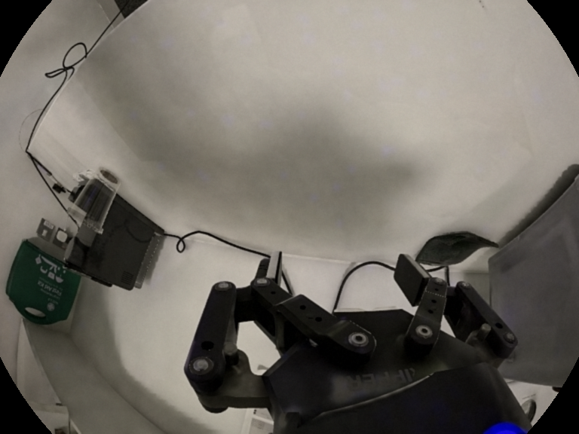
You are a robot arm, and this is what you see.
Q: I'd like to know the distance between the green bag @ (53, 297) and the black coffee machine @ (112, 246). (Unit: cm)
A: That's roughly 57 cm.
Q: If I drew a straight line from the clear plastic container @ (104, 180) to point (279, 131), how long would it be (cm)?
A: That's roughly 42 cm.
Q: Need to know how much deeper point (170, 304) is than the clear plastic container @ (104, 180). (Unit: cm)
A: Point (170, 304) sits 22 cm further back.
